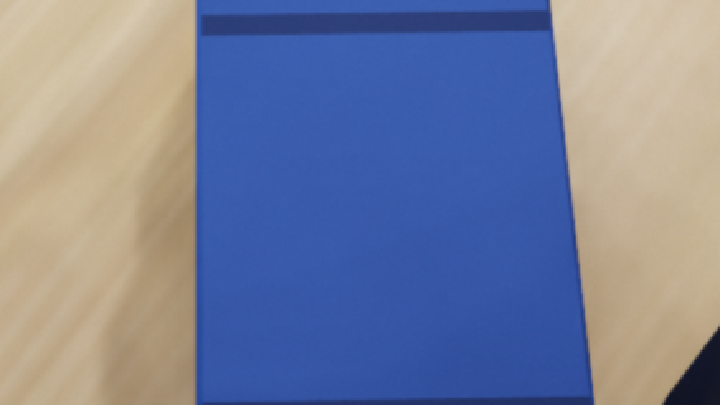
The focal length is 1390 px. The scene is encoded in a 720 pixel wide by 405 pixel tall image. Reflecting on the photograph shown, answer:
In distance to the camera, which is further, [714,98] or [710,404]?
[714,98]

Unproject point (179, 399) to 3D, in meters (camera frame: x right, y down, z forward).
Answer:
(-0.021, 0.022, 0.158)

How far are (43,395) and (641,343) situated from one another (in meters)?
0.069

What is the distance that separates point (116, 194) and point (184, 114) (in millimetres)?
13

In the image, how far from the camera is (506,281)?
0.104 meters

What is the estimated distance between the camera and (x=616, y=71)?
17.8cm

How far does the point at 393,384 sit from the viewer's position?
0.101 metres

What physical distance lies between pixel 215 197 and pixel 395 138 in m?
0.015

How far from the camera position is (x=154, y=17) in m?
0.176

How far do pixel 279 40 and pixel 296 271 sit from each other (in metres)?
0.020

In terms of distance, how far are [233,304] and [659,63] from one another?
0.306 feet

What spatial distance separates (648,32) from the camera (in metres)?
0.180

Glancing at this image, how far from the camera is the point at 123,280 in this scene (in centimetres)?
16.3

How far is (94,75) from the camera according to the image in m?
0.173

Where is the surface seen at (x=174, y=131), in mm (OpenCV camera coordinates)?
(-23, -9, 171)

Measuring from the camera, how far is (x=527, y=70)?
111 millimetres

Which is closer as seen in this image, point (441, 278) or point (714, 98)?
point (441, 278)

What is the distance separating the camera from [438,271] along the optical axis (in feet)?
0.342

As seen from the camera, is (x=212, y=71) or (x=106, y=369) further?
(x=106, y=369)

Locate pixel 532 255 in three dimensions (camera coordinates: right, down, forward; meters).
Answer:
(0.013, 0.004, 0.105)

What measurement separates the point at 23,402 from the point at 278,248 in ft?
0.211
